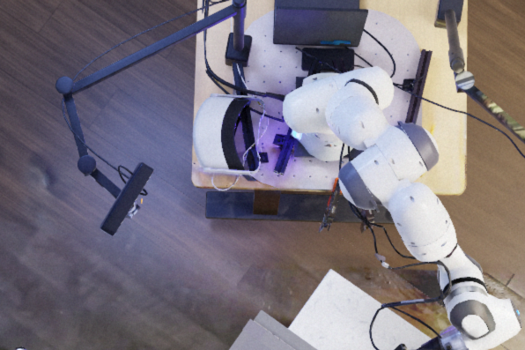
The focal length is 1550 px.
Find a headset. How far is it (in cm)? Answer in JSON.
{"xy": [216, 150], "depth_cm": 379.3}
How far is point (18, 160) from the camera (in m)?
4.671
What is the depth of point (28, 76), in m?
4.713
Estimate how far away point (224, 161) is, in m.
3.797
